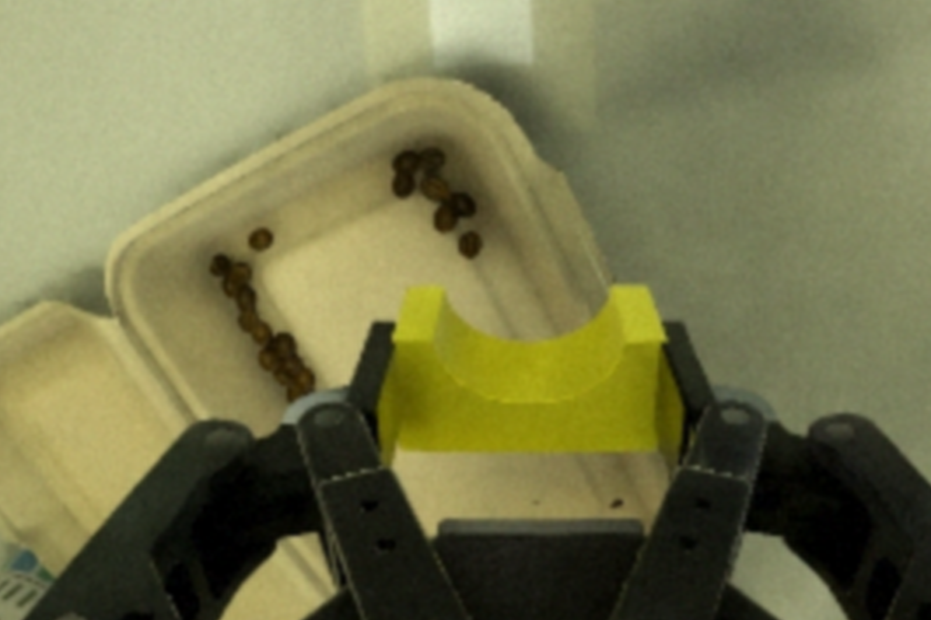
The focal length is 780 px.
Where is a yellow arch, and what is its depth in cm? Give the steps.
Pixel: (439, 380)
Edges: (399, 369), (657, 369)
Span in pixels = 657 - 399 = 258 px
Real span: about 5.6 cm
Depth = focal length * real span / span in pixels = 780 * 5.6 / 258 = 16.9 cm
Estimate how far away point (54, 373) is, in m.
0.304
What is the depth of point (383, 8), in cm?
24.6
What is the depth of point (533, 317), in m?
0.288
